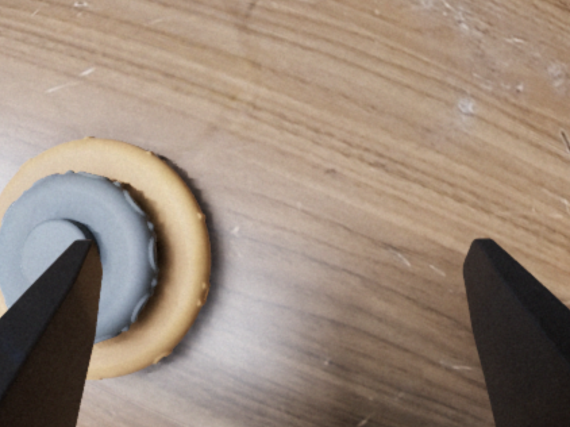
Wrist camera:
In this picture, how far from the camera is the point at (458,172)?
The depth is 20.4 cm.
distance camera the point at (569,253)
It's roughly 20.3 cm from the lens.
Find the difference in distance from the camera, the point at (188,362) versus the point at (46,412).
11.4 cm, approximately.
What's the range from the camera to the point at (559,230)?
I'd say 20.4 cm.
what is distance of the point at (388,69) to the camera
It's 20.8 cm away.
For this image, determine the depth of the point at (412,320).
It's roughly 19.7 cm from the lens.
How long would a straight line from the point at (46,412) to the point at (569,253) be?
I get 21.1 cm.
